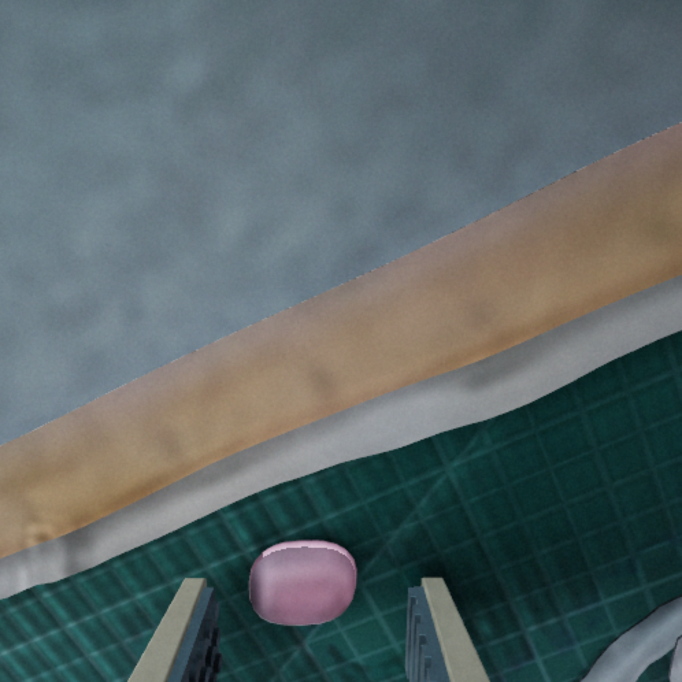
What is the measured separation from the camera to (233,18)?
0.064 m

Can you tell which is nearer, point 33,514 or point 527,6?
point 527,6

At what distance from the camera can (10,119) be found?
0.227ft

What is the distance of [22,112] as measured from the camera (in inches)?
2.72

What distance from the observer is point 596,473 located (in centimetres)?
9.5

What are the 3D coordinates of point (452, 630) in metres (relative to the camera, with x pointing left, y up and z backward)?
(-0.019, -0.050, -0.074)

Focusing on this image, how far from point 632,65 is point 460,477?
0.082 metres

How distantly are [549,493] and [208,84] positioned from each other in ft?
0.345

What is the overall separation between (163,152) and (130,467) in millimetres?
63

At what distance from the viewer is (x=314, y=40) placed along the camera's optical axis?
0.212 ft

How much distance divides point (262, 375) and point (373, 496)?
3.7 cm

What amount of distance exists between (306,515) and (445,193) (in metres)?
0.073

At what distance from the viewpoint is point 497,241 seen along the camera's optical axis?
0.256ft

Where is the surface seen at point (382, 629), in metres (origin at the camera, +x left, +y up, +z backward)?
(-0.010, -0.071, -0.105)

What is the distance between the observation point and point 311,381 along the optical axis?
8.5cm

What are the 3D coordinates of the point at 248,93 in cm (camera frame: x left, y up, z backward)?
(1.5, 3.9, -6.7)

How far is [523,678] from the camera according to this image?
0.111 m

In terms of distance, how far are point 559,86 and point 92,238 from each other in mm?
85

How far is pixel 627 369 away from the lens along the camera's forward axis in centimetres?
8.9

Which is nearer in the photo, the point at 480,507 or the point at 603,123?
the point at 603,123

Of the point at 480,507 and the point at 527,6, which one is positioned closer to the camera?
the point at 527,6
